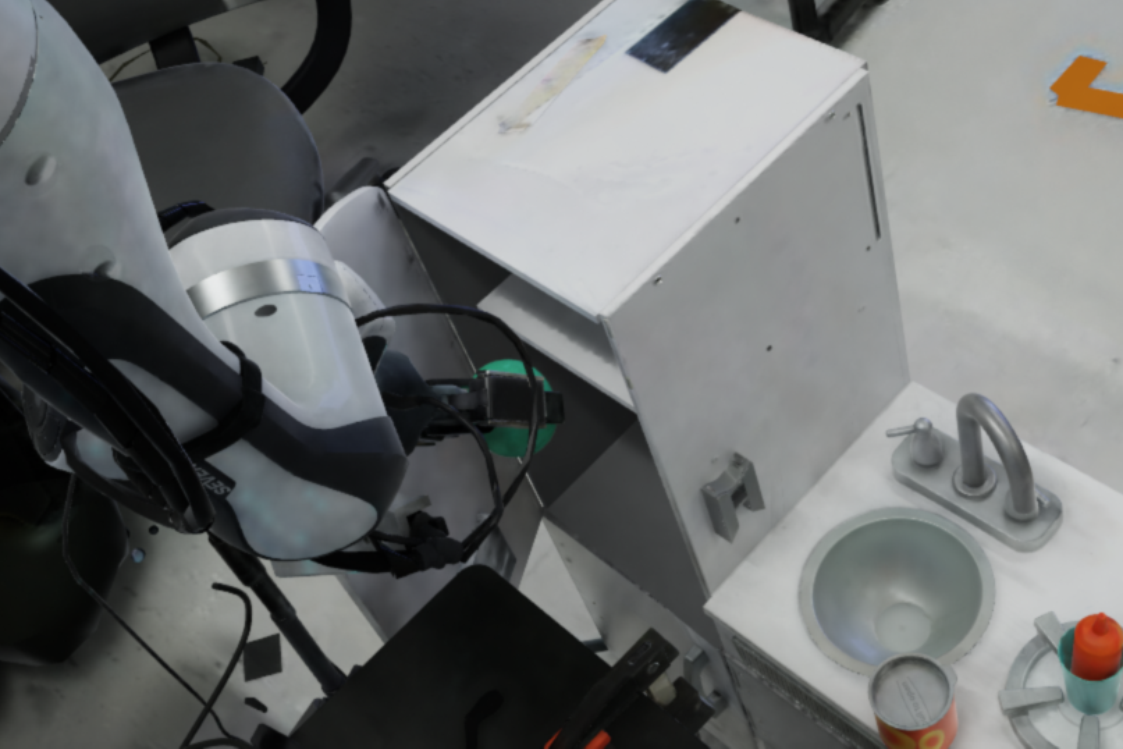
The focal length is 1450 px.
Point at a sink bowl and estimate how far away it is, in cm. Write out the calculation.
Position in the image: (856, 575)
Edge pixels: (800, 605), (993, 575)
Apparent span = √((993 - 800)² + (605 - 575)²) = 195 px
Real span ≈ 16.5 cm
Distance from the camera = focal length × real span / apparent span = 1450 × 16.5 / 195 = 122.7 cm
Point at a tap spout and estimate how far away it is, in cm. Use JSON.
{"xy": [1020, 485], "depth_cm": 113.5}
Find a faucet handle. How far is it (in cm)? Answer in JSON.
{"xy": [931, 450], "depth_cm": 127.9}
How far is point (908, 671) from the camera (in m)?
1.146
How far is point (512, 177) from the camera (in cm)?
111.8
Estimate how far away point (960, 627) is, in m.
1.256
